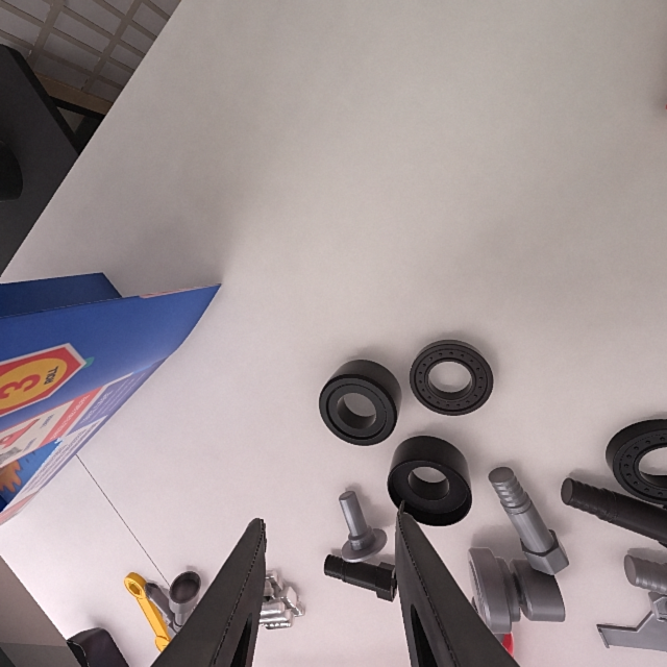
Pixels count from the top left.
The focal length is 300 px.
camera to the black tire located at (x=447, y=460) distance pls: 16 cm.
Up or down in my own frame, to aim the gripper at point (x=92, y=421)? Down.
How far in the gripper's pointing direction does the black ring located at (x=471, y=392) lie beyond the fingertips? 7 cm.
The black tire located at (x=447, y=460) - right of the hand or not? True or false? True.
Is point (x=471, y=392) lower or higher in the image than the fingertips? Higher.
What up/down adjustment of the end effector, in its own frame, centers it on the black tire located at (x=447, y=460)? Down by 4 cm.
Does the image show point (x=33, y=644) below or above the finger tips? Below.
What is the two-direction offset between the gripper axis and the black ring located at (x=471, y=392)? Right by 7 cm, then up by 0 cm.
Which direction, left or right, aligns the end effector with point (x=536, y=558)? Right.
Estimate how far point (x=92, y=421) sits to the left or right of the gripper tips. Left by 20 cm.
